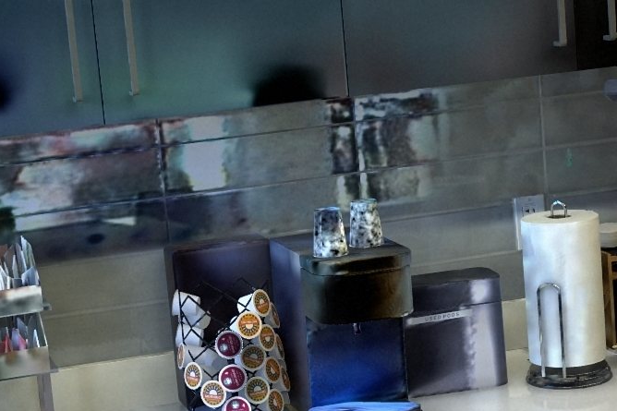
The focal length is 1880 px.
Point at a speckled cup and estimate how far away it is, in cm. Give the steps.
Location: (365, 216)
Edges: (366, 198), (366, 247)
Size in the image = 247 - 198 = 49 px
True size ~ 9.0 cm
Depth = focal length * true size / size in the image = 1880 * 9.0 / 49 = 345.3 cm
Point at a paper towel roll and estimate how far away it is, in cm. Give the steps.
Location: (577, 238)
Edges: (559, 209), (568, 367)
Size in the image = sqrt((568 - 559)**2 + (367 - 209)**2) = 158 px
True size ~ 30.4 cm
Depth = focal length * true size / size in the image = 1880 * 30.4 / 158 = 361.7 cm
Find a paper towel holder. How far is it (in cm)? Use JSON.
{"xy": [541, 369], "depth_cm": 363.9}
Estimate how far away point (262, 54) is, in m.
3.35
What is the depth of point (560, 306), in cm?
354.7
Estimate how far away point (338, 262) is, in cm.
331.8
